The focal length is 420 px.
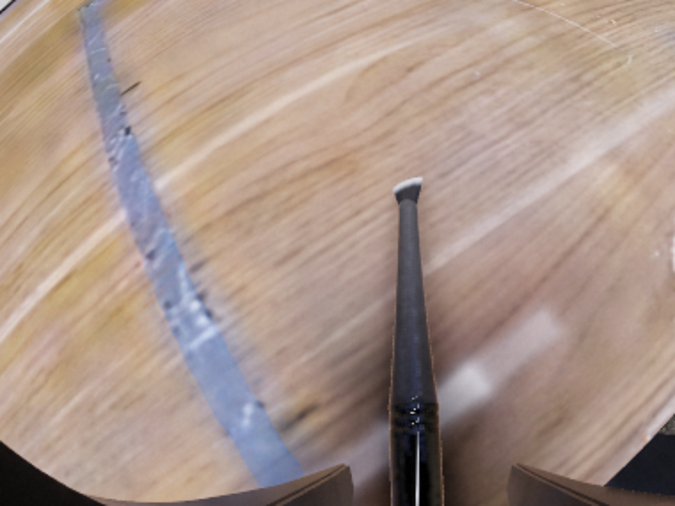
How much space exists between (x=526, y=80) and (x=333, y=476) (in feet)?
0.63

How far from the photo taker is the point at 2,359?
17.8 cm

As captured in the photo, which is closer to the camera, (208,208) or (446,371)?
(446,371)

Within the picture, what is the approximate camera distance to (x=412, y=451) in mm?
116

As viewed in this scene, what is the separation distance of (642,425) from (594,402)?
25 mm

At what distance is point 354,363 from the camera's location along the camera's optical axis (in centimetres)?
14.8

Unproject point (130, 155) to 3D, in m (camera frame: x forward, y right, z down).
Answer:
(0.201, -0.112, -0.053)

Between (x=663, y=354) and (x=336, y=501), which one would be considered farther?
(x=663, y=354)

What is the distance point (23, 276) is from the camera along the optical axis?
19.1 centimetres

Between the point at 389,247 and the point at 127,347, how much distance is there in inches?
4.80

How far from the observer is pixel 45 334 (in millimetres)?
177

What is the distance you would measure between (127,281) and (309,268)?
0.09 meters

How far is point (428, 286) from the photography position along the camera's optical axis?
15.3cm

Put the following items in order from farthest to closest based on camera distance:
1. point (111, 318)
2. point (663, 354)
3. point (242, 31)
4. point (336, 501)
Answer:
1. point (242, 31)
2. point (111, 318)
3. point (663, 354)
4. point (336, 501)

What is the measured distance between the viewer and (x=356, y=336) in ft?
0.50

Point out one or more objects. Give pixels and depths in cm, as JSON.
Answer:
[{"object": "black makeup brush", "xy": [416, 419], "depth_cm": 12.0}]

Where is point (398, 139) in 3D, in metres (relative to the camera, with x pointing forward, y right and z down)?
(0.177, 0.026, -0.050)

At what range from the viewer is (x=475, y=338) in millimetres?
144
